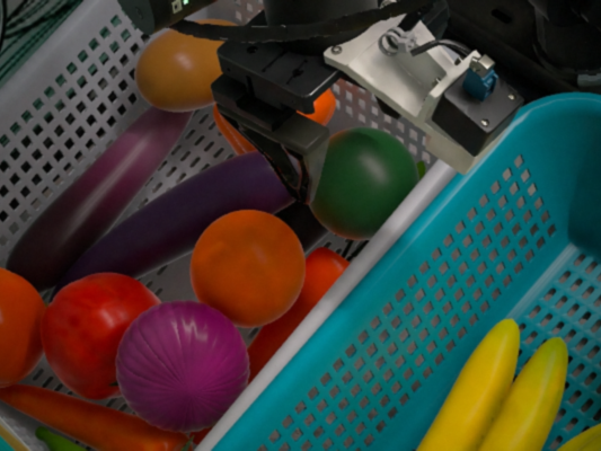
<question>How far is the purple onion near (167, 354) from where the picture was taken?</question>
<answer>92.6 cm</answer>
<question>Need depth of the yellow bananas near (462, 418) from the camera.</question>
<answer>93.9 cm</answer>
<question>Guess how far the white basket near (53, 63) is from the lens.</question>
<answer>103.2 cm</answer>
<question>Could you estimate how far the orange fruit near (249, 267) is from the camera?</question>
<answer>94.7 cm</answer>
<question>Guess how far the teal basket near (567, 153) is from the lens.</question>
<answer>96.2 cm</answer>
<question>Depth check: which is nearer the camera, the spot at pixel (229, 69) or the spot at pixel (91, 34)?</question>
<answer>the spot at pixel (229, 69)</answer>
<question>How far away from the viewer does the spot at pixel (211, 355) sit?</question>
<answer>93.2 cm</answer>
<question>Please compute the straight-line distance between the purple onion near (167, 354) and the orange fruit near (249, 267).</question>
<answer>6.9 cm</answer>
